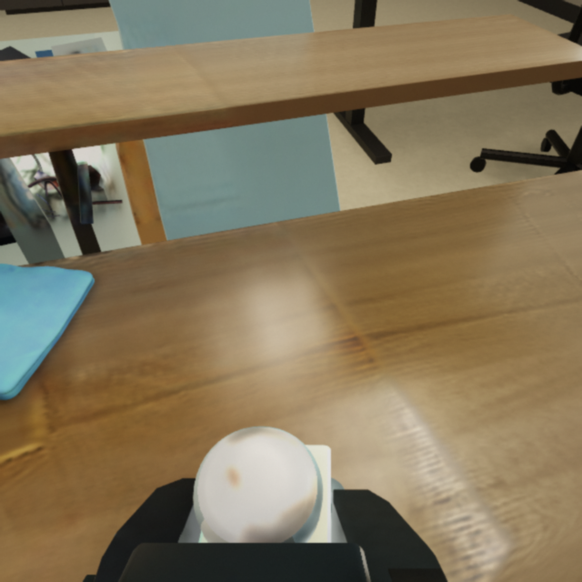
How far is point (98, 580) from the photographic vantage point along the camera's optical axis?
3.29 inches

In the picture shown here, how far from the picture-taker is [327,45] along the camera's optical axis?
44.3 cm

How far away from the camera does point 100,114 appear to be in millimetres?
338

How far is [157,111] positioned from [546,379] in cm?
32.5

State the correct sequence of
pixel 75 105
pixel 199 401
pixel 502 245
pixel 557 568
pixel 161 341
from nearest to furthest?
pixel 557 568 → pixel 199 401 → pixel 161 341 → pixel 75 105 → pixel 502 245

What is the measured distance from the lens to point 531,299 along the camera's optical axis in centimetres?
34.1

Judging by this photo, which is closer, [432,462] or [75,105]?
[432,462]

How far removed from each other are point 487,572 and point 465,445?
63 millimetres

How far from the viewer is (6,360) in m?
0.293

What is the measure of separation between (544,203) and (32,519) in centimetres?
45.8

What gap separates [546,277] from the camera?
14.06 inches

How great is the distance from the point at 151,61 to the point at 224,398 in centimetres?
31.4

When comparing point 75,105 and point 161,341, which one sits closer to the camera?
point 161,341

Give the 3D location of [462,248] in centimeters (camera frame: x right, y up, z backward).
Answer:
(14.2, 3.5, -38.2)

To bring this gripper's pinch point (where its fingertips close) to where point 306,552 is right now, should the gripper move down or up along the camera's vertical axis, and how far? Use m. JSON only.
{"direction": "up", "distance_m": 0.030}

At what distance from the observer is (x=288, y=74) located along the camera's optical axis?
1.283ft

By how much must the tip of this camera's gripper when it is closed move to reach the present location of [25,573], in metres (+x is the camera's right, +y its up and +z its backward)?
(-0.118, -0.071, -0.093)

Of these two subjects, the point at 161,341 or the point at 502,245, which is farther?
the point at 502,245

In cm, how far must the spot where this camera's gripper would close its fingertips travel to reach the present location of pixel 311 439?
14.2

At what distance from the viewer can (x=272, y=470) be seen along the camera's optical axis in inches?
3.75

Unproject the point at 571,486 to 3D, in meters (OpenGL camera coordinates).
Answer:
(0.148, -0.104, -0.244)

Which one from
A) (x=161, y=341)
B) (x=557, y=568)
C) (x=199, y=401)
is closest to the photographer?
(x=557, y=568)

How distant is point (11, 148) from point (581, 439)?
0.408 meters

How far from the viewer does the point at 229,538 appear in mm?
88

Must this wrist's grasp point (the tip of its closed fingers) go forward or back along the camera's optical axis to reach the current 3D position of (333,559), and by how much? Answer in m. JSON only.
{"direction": "back", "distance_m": 0.070}

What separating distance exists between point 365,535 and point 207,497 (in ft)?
0.112

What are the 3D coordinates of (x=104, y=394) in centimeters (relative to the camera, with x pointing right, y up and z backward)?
(-11.6, -6.4, -28.5)
